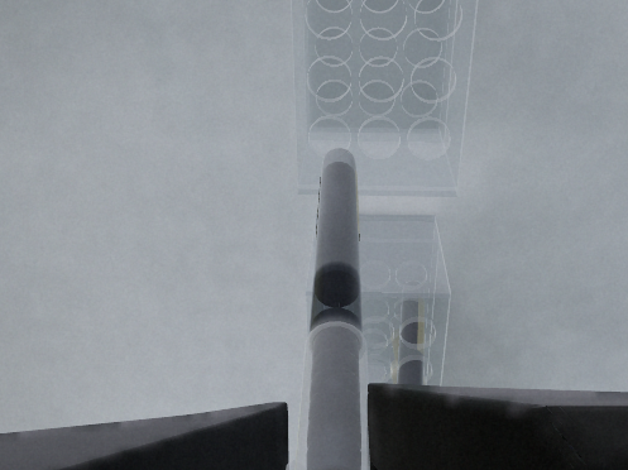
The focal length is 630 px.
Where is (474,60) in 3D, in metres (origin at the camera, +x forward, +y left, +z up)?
(0.226, -0.058, 0.064)

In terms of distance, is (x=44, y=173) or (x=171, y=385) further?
(x=171, y=385)

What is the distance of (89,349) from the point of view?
309 millimetres

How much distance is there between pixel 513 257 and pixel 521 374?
6.8cm

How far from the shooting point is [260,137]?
0.811ft

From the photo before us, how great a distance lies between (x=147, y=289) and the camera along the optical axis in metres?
0.29

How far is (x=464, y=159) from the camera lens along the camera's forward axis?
24.6 centimetres

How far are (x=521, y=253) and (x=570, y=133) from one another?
56 millimetres

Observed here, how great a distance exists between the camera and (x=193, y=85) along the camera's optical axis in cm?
23.8

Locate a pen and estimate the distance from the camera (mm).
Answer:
(340, 365), 99 mm

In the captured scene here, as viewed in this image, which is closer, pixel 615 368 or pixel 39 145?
pixel 39 145

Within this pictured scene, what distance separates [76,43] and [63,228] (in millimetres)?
81

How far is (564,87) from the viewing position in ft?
0.75

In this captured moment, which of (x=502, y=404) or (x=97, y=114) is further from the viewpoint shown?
(x=97, y=114)

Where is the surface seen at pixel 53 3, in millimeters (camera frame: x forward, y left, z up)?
(227, 92, 82)

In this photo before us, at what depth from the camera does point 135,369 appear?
314 mm

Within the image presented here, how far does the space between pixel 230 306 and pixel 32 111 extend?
115 millimetres

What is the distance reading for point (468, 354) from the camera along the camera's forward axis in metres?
0.30
